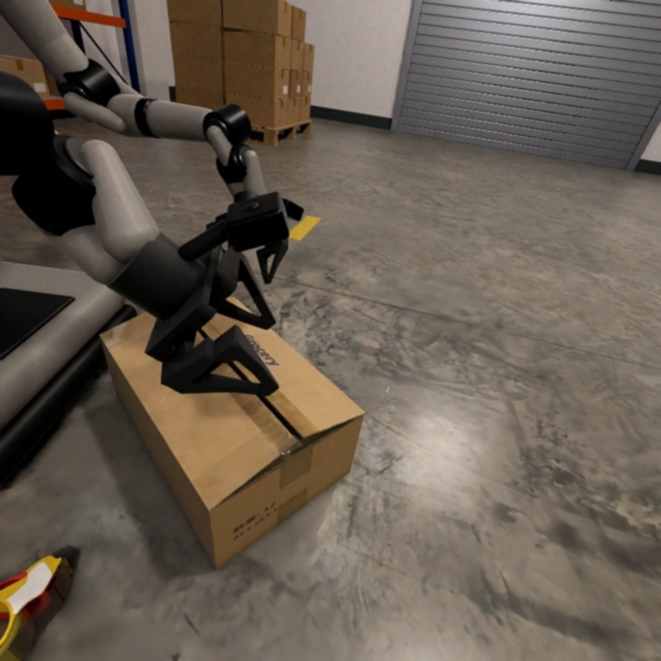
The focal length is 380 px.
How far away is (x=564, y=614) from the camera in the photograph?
58.9 cm

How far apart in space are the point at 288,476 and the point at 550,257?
1849 mm

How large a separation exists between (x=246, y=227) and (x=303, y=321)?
909 millimetres

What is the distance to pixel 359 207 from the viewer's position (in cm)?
219.2

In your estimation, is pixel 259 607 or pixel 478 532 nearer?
pixel 259 607

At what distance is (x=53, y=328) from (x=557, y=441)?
42.90 inches

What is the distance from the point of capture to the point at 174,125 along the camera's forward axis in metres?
0.65

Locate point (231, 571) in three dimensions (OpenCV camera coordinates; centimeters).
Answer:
(-15.2, 37.2, 58.2)

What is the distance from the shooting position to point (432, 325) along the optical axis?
1.23 meters

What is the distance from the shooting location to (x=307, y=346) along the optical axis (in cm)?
106.6

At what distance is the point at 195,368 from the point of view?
26.9 centimetres

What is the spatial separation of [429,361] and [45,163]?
97.3cm

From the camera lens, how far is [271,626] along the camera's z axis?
532 millimetres

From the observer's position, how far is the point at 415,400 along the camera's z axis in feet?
3.08

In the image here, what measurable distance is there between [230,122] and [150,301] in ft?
1.52

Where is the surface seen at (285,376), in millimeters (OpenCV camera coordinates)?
(-80, 82, 671)

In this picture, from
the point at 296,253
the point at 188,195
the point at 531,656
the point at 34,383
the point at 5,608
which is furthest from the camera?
the point at 188,195

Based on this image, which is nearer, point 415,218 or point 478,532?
point 478,532

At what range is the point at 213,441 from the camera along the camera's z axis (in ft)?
1.80

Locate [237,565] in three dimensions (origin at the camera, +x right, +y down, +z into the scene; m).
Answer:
(-0.145, 0.368, 0.589)

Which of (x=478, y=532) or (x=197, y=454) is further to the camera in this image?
(x=478, y=532)

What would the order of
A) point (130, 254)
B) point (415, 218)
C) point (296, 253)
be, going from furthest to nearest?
point (415, 218) > point (296, 253) > point (130, 254)

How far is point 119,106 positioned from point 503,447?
1.03 metres
